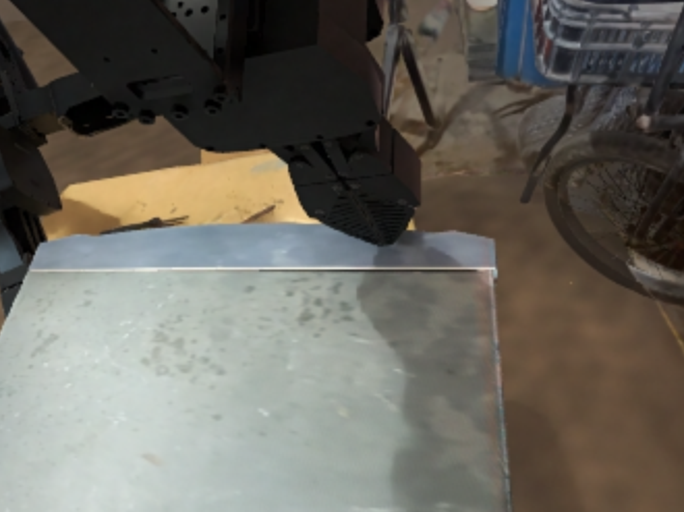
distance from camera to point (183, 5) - 0.265 m.
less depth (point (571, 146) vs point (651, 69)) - Point (651, 69).
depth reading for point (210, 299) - 0.415 m.
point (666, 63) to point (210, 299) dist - 1.013 m.
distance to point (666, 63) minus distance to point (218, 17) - 0.948 m.
